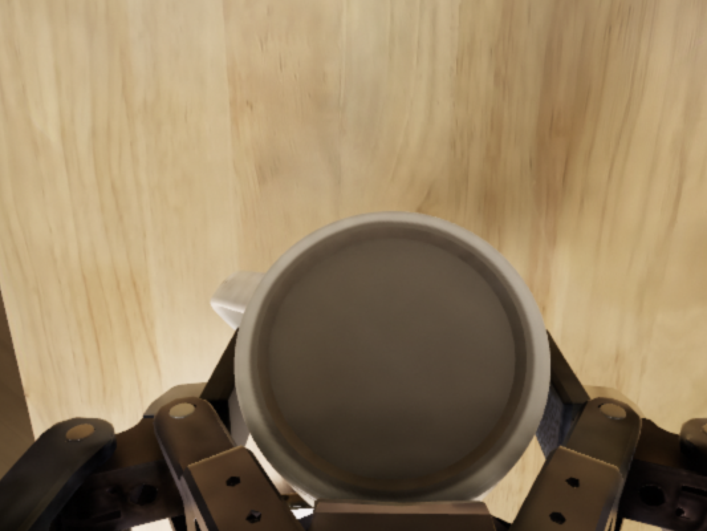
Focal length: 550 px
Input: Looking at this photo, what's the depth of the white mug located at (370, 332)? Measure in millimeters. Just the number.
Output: 122
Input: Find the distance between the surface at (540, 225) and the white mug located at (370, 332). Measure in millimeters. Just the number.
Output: 155
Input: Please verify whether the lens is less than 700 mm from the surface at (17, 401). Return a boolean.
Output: false
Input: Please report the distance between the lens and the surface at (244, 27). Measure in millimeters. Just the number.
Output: 237
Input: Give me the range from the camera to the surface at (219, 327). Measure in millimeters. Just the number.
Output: 295
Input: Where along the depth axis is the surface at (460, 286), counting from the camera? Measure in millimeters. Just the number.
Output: 125
